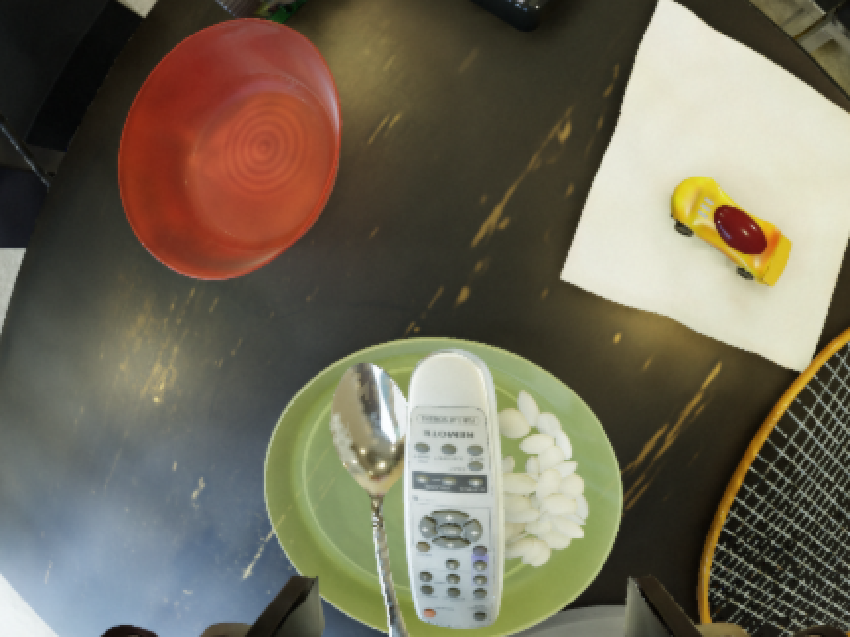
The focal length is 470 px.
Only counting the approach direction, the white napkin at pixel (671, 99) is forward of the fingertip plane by 8.1 cm.
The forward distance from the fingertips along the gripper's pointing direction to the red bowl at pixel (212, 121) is 8.4 cm.
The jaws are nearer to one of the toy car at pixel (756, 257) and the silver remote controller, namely the silver remote controller.
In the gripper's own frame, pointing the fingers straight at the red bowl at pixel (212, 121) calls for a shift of 14.6 cm left and 19.1 cm up.
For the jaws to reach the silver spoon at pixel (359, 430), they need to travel 5.9 cm left, 2.8 cm up and 10.7 cm forward.
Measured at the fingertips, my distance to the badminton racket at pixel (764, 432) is 19.4 cm.
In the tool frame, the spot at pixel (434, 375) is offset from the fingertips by 1.7 cm left, 6.0 cm up and 7.5 cm forward.
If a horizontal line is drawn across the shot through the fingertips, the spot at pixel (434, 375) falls above it.
